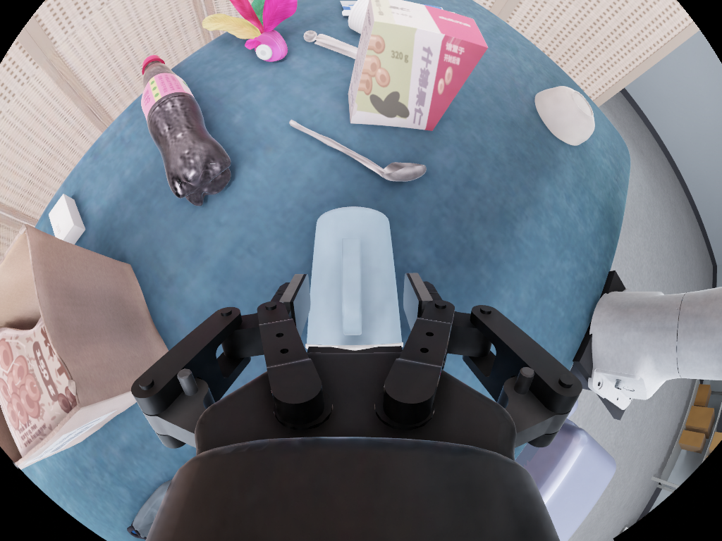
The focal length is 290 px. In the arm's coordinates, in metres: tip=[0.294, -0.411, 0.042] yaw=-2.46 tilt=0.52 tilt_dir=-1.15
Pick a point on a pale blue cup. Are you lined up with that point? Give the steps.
Pale blue cup: at (358, 315)
Going straight down, the gripper lands at: (351, 294)
Gap right in the image ≈ 0.004 m
Gap up in the image ≈ -0.014 m
Image right, in the arm's axes = (cos(yaw), sin(yaw)) = (cos(-2.46), sin(-2.46)) = (-0.777, -0.630)
Image up, in the arm's axes = (-sin(yaw), cos(yaw)) = (0.630, -0.777)
Move = gap right · image right + gap up · image up = 0.004 · (-0.777, -0.630) + (-0.014) · (0.630, -0.777) = (-0.012, 0.008) m
New position = tip + move = (0.294, -0.411) + (-0.012, 0.008) = (0.282, -0.403) m
Distance to move = √((-0.012)² + 0.008²) = 0.014 m
Lined up (within 0.02 m)? 0.014 < 0.02, so yes
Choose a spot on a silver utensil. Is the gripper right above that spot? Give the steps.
Silver utensil: at (330, 45)
Going straight down, the gripper lands at: (351, 294)
Gap right in the image ≈ -0.022 m
Gap up in the image ≈ 0.352 m
Image right, in the arm's axes = (cos(yaw), sin(yaw)) = (cos(-2.46), sin(-2.46)) = (-0.777, -0.630)
Image up, in the arm's axes = (-sin(yaw), cos(yaw)) = (0.630, -0.777)
Move = gap right · image right + gap up · image up = -0.022 · (-0.777, -0.630) + 0.352 · (0.630, -0.777) = (0.239, -0.260) m
New position = tip + move = (0.294, -0.411) + (0.239, -0.260) = (0.533, -0.671) m
Distance to move = √(0.239² + (-0.260)²) = 0.353 m
Lined up (within 0.02 m)? 0.353 ≥ 0.02, so no
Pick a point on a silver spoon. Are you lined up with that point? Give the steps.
Silver spoon: at (400, 170)
Going straight down, the gripper lands at: (351, 294)
Gap right in the image ≈ 0.058 m
Gap up in the image ≈ 0.127 m
Image right, in the arm's axes = (cos(yaw), sin(yaw)) = (cos(-2.46), sin(-2.46)) = (-0.777, -0.630)
Image up, in the arm's axes = (-sin(yaw), cos(yaw)) = (0.630, -0.777)
Move = gap right · image right + gap up · image up = 0.058 · (-0.777, -0.630) + 0.127 · (0.630, -0.777) = (0.035, -0.135) m
New position = tip + move = (0.294, -0.411) + (0.035, -0.135) = (0.329, -0.546) m
Distance to move = √(0.035² + (-0.135)²) = 0.139 m
Lined up (within 0.02 m)? 0.139 ≥ 0.02, so no
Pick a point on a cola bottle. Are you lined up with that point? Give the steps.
Cola bottle: at (187, 139)
Going straight down, the gripper lands at: (351, 294)
Gap right in the image ≈ -0.150 m
Gap up in the image ≈ 0.141 m
Image right, in the arm's axes = (cos(yaw), sin(yaw)) = (cos(-2.46), sin(-2.46)) = (-0.777, -0.630)
Image up, in the arm's axes = (-sin(yaw), cos(yaw)) = (0.630, -0.777)
Move = gap right · image right + gap up · image up = -0.150 · (-0.777, -0.630) + 0.141 · (0.630, -0.777) = (0.205, -0.015) m
New position = tip + move = (0.294, -0.411) + (0.205, -0.015) = (0.499, -0.426) m
Distance to move = √(0.205² + (-0.015)²) = 0.206 m
Lined up (within 0.02 m)? 0.206 ≥ 0.02, so no
